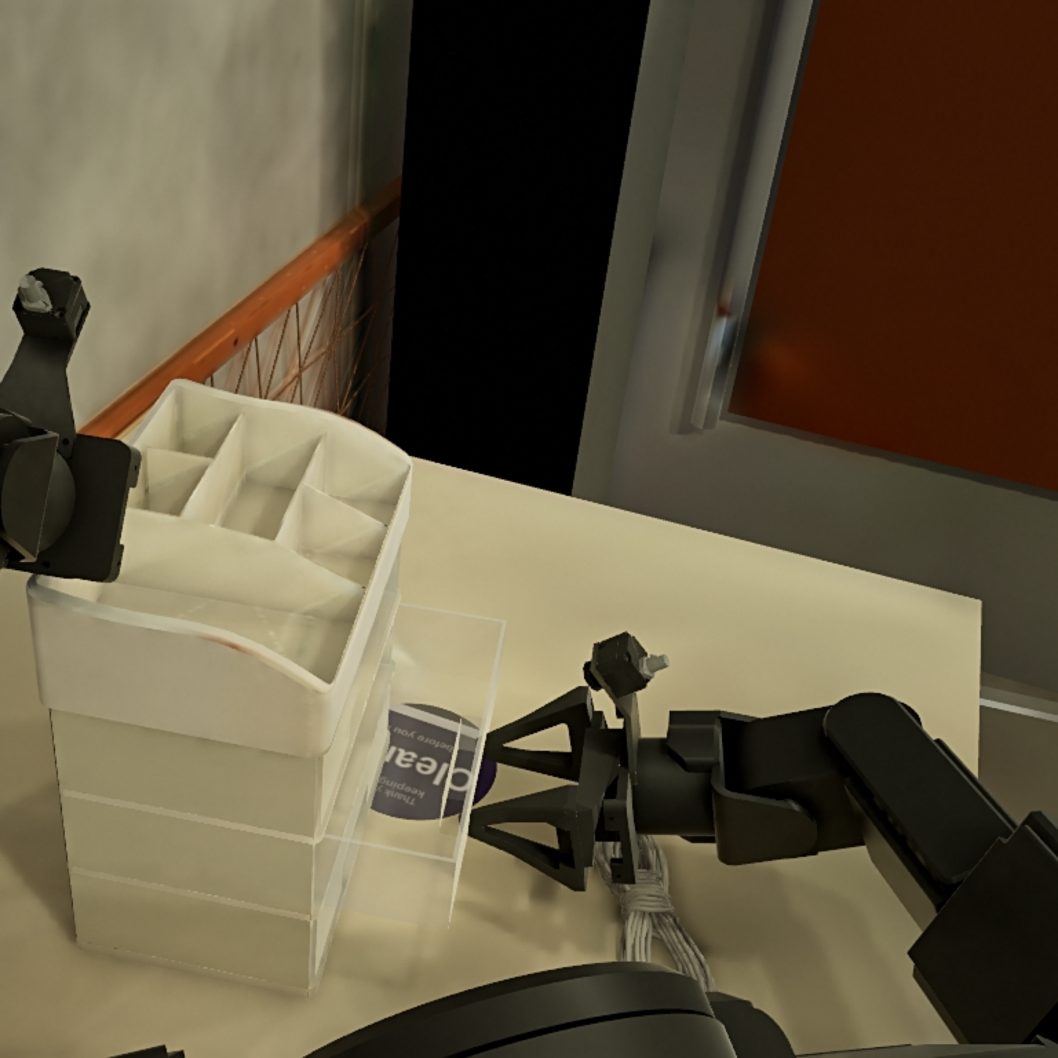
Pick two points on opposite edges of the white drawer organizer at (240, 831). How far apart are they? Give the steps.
Real size ≈ 34.7 cm
Opposite edges: (192, 973), (309, 406)
Apparent size = √((309 − 192)² + (973 − 406)²) = 579 px
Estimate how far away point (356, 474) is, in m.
0.848
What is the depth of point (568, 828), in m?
0.752
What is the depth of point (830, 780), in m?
0.728
